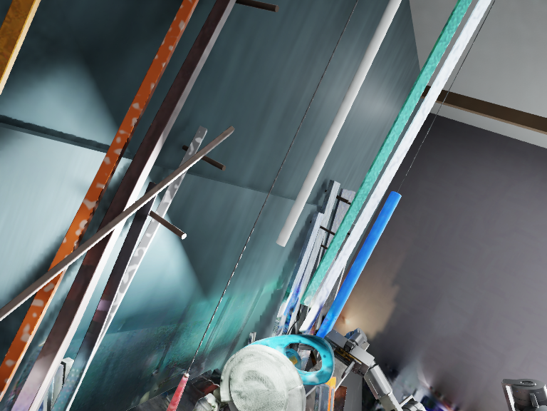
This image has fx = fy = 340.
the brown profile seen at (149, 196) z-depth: 56 cm
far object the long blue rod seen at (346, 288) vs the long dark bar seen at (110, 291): The long blue rod
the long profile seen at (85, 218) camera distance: 59 cm
